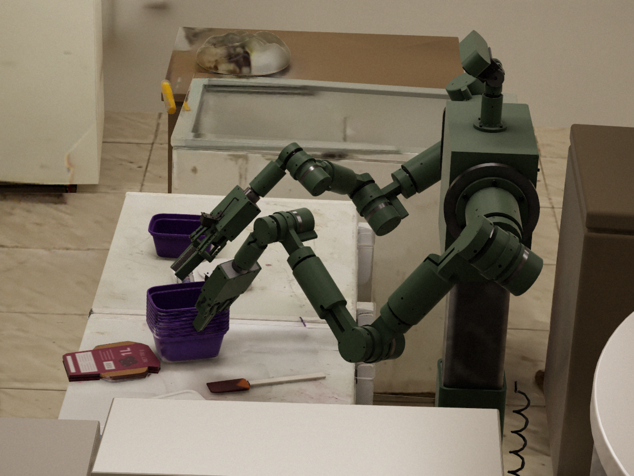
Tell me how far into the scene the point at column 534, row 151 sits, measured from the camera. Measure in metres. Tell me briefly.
Maybe 3.85 metres.

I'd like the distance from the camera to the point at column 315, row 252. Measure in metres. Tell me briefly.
It's 4.69 metres away.

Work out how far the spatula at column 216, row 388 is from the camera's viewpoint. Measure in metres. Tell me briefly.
It's about 4.02 metres away.

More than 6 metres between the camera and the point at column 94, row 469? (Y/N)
N

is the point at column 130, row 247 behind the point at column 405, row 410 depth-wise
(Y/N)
Y

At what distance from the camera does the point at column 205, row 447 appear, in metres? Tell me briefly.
2.55 metres.

